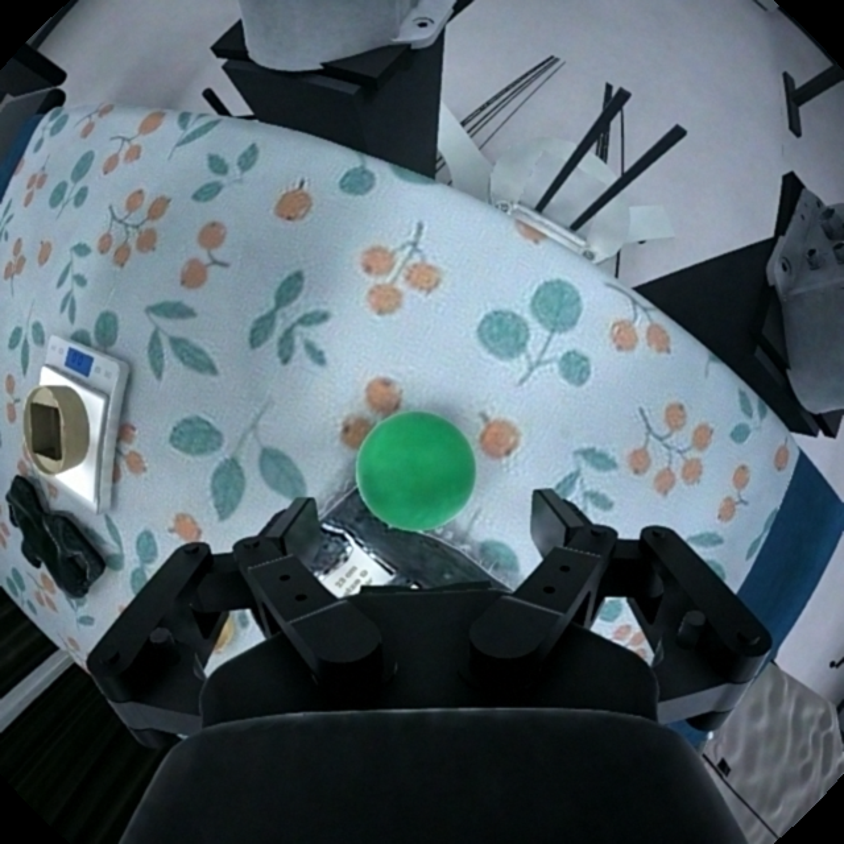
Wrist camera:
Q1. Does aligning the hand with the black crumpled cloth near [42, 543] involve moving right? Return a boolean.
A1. false

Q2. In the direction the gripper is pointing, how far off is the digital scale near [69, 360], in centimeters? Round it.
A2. 7 cm

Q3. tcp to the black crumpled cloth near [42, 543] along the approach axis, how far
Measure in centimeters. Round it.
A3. 6 cm

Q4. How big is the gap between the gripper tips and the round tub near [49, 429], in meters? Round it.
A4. 0.30 m

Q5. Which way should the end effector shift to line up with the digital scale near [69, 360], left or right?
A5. left

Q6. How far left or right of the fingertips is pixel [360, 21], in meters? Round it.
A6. left by 0.04 m

